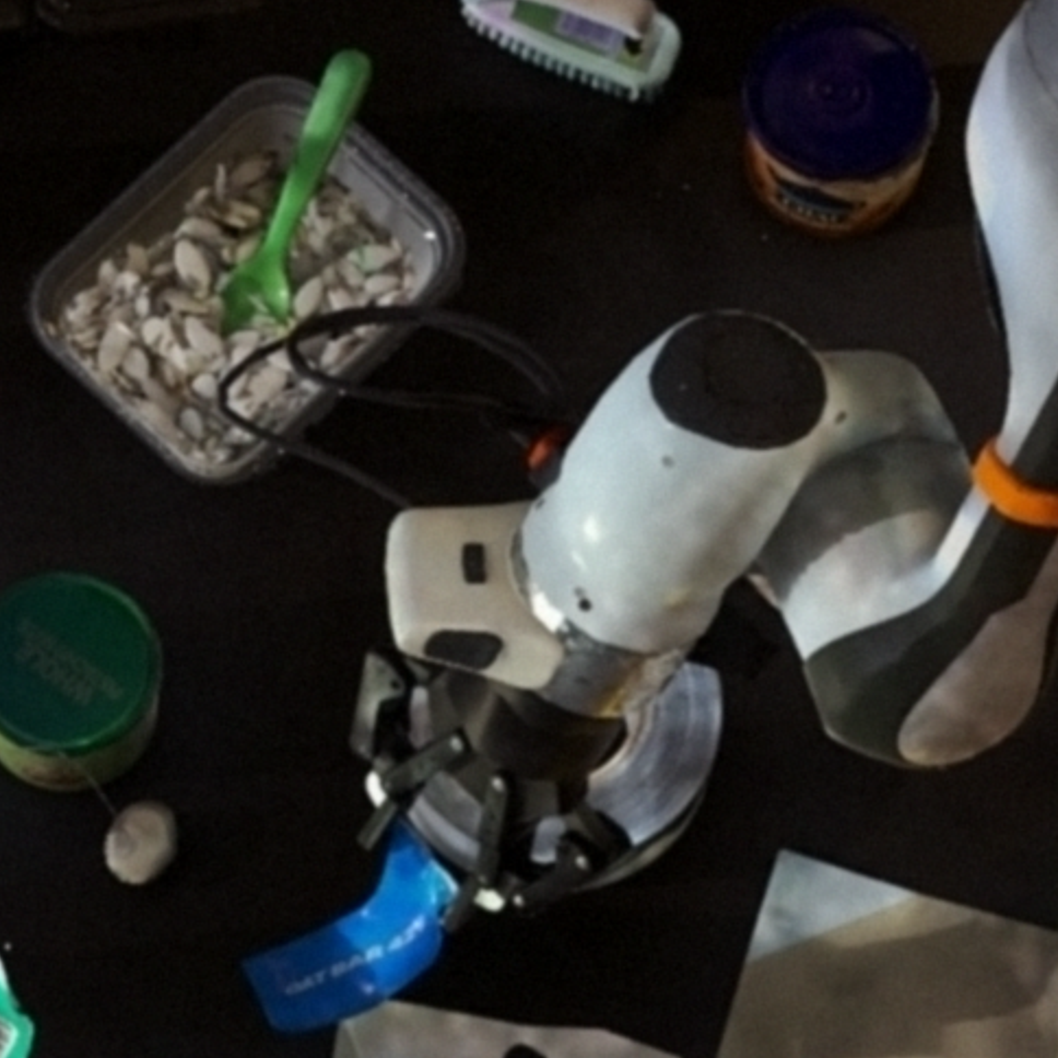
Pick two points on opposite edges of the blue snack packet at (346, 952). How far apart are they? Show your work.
Physical size ≈ 10.2 cm
Opposite edges: (271, 1023), (441, 865)
Size in the image = sqrt((441 - 271)^2 + (1023 - 865)^2) = 232 px
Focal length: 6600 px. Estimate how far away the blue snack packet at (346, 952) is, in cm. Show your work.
Distance = focal length * physical size / size in the image = 6600 * 10.2 / 232 = 290.2 cm
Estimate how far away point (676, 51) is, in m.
3.17
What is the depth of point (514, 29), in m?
3.17
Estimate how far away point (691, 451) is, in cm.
262.7
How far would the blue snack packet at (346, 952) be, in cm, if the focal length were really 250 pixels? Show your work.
Distance = focal length * physical size / size in the image = 250 * 10.2 / 232 = 11.0 cm
